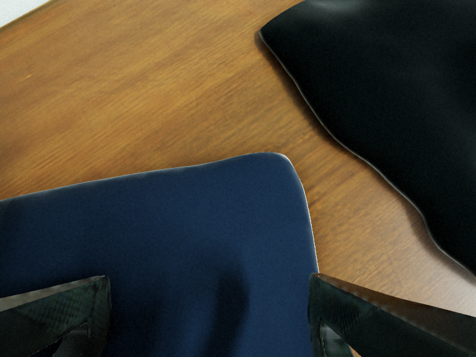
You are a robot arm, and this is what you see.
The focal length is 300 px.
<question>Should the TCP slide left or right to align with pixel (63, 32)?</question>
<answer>Left.</answer>
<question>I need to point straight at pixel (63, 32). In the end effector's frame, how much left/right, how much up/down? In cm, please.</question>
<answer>Left: 11.9 centimetres, up: 11.4 centimetres.</answer>
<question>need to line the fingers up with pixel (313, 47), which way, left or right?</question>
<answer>Right.</answer>
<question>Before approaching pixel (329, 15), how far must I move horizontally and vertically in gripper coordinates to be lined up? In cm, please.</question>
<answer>Right: 6.6 centimetres, up: 11.6 centimetres.</answer>
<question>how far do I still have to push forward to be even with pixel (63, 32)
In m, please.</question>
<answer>0.154 metres.</answer>
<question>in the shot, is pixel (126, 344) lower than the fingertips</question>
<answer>Yes.</answer>
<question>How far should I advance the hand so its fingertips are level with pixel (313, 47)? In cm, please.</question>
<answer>10.9 centimetres.</answer>
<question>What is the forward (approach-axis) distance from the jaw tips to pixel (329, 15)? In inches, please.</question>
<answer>4.9 inches.</answer>
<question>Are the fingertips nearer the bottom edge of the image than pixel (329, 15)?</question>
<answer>Yes.</answer>
